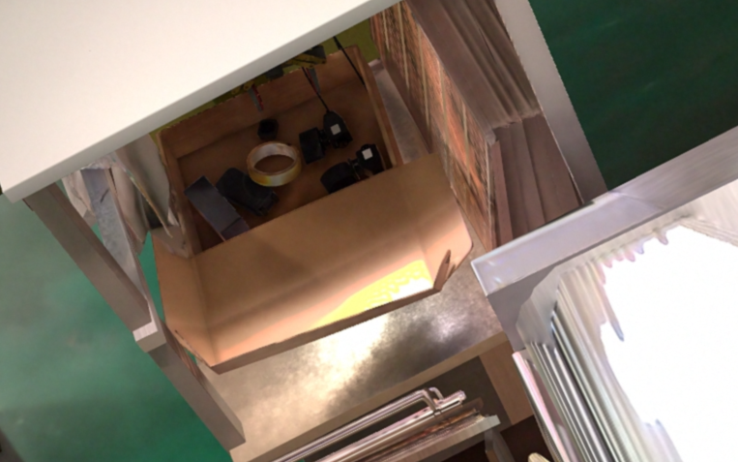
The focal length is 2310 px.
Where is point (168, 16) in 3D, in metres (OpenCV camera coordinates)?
(-0.255, -0.273, 2.943)

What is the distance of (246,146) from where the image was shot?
3.839m

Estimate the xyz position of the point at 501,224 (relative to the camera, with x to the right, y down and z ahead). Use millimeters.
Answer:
(200, -10, 3477)

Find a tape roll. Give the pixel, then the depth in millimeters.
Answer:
[278, 180], 3737 millimeters

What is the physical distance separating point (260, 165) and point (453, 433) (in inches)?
33.89

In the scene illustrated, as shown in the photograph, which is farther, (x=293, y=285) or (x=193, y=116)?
(x=193, y=116)

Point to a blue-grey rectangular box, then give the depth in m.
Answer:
(217, 206), 3.732 m

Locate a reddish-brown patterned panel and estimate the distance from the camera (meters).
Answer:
[463, 154], 3.501 meters

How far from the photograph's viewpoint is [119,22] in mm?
2965

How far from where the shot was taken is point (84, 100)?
2914 millimetres

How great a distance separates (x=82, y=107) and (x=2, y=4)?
0.236 metres

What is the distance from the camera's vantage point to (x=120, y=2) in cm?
298.4

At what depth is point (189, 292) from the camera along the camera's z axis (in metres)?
3.587

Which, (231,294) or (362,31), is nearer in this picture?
(231,294)

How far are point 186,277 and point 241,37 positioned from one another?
0.800 metres

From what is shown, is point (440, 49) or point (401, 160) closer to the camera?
point (440, 49)

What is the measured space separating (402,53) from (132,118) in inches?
34.48

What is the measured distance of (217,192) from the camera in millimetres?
3747

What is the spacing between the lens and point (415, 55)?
3.580m

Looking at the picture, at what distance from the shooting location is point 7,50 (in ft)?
9.851
